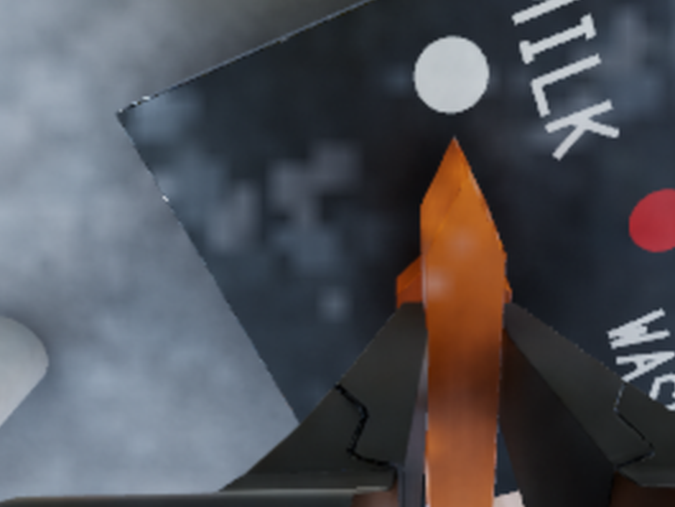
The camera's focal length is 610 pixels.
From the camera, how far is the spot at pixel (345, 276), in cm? Roughly 12.4 cm.
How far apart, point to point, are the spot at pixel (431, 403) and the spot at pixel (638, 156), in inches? I get 2.3 in.
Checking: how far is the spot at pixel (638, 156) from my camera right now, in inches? The spot at pixel (638, 156) sits about 4.3 in away.
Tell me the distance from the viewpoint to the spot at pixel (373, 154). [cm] The camera is 11.3 cm from the spot at pixel (373, 154).
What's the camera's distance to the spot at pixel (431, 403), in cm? Depth: 10.2 cm.
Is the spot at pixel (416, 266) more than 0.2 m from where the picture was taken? nope
